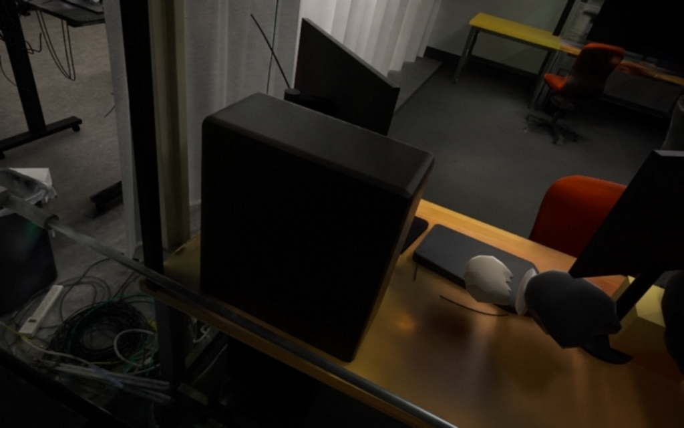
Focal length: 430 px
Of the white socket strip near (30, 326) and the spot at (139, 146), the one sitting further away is the white socket strip near (30, 326).
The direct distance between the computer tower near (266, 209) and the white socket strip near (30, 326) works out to 1.509 m.
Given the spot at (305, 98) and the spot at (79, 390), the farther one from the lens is the spot at (79, 390).
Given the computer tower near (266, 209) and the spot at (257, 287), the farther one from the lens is the spot at (257, 287).
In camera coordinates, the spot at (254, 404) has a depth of 1.715 m.
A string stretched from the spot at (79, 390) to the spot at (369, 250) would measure 1.452 m.
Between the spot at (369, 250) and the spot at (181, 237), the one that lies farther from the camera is the spot at (181, 237).
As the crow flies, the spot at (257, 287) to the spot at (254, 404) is 0.916 m.
